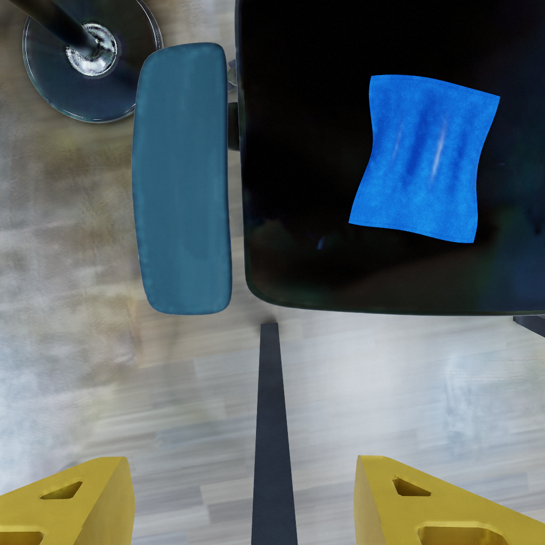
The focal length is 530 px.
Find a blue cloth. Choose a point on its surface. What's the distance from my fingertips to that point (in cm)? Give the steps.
Where the fingertips would meet: at (243, 471), depth ≈ 9.1 cm
Blue cloth: at (443, 115), depth ≈ 68.8 cm
Forward = object depth - fingertip depth = 68.8 - 9.1 = 59.7 cm
Right of the fingertips ≈ 22.8 cm
Down from the fingertips ≈ -23.9 cm
Total distance = √(forward² + right² + down²) = √(59.7² + 22.8² + (-23.9)²) = 68.2 cm
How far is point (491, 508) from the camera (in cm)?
7.1
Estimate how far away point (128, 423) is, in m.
1.339
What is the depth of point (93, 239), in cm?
127.2
